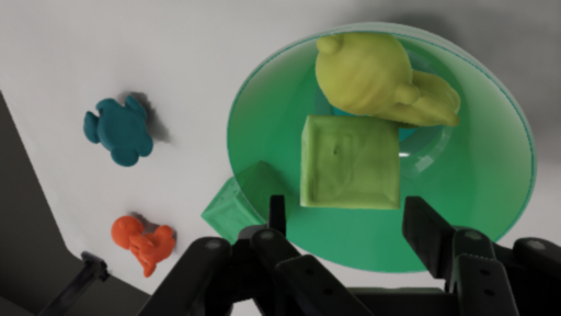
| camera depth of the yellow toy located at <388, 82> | 145mm |
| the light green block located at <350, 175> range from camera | 190mm |
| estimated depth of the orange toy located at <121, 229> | 421mm |
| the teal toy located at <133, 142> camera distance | 299mm |
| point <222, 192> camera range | 315mm |
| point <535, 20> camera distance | 175mm |
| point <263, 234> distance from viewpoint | 117mm |
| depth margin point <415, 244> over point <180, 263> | 50mm |
